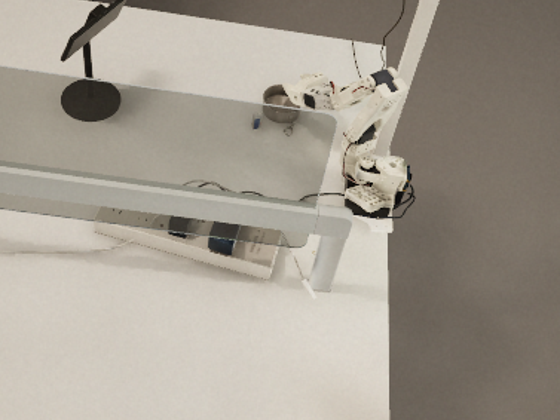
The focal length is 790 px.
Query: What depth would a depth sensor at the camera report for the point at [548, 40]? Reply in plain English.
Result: The camera is 3.00 m from the point at [548, 40].
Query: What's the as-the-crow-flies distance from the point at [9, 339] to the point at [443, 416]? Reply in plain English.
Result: roughly 1.20 m
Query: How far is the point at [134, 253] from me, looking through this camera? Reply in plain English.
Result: That's 1.30 m.
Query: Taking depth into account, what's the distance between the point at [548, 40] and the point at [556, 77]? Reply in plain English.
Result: Approximately 0.21 m.
